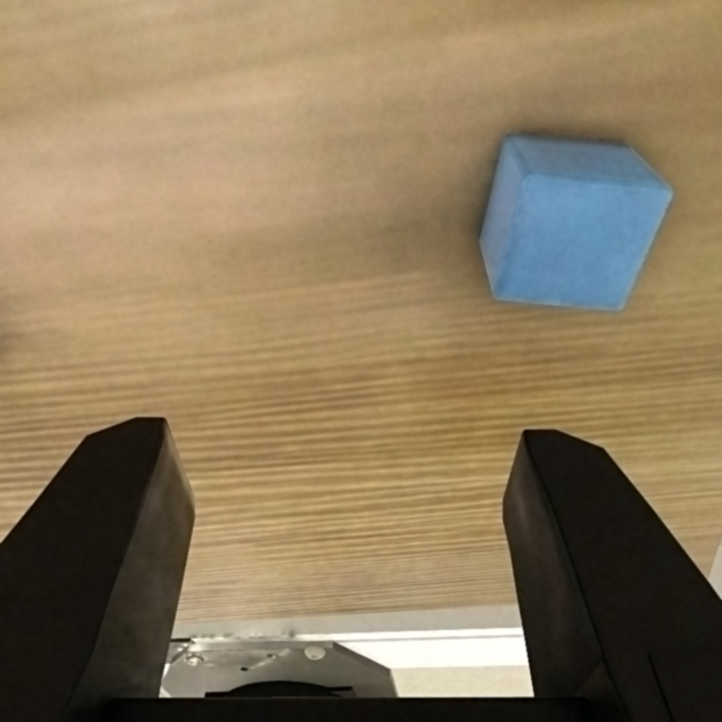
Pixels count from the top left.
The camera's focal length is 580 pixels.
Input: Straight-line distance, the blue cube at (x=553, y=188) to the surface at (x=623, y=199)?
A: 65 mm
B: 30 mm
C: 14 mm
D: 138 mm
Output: C
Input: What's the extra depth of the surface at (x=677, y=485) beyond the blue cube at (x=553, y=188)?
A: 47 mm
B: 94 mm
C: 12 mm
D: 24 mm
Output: B
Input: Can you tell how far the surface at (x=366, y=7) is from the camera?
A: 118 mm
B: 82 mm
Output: A
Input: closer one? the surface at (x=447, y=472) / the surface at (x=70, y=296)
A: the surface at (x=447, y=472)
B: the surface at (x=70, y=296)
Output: B
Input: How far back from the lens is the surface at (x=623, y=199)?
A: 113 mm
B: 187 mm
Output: A
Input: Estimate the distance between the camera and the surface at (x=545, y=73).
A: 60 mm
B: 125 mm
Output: B
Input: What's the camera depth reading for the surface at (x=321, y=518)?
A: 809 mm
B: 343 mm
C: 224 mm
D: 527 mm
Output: C
